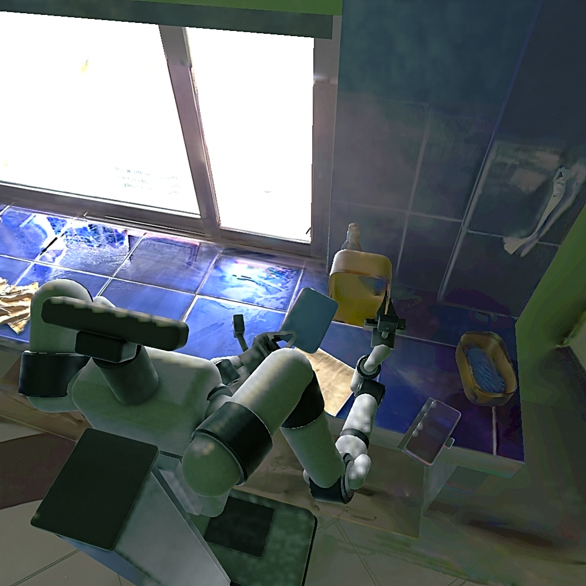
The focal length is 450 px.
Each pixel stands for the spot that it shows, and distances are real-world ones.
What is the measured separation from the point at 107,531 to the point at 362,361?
67.6cm

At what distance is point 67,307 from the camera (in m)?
0.525

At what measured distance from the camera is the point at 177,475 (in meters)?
0.669

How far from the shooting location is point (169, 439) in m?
0.621

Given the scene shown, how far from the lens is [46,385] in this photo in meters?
0.635

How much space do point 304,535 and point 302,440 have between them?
3.037ft

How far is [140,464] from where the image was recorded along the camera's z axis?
1.888 ft

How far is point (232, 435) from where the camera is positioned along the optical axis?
1.866ft

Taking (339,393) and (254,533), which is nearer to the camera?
(339,393)

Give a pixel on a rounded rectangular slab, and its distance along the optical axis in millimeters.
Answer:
[414,444], 1062 millimeters

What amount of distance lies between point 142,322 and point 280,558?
47.65 inches

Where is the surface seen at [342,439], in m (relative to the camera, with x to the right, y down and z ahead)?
(0.102, 0.302, 0.918)

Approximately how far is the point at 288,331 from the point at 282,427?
318mm

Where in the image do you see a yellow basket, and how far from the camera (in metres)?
[468, 338], 1.223 metres

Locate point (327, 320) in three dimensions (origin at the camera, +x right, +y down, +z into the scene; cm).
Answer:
(8.2, 6.4, 104.0)

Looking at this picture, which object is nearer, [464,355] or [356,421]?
[356,421]

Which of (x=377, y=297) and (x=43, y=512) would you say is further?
(x=377, y=297)

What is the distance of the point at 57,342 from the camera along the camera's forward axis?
64.8 cm

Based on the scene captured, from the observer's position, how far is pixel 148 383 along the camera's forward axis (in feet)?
1.926
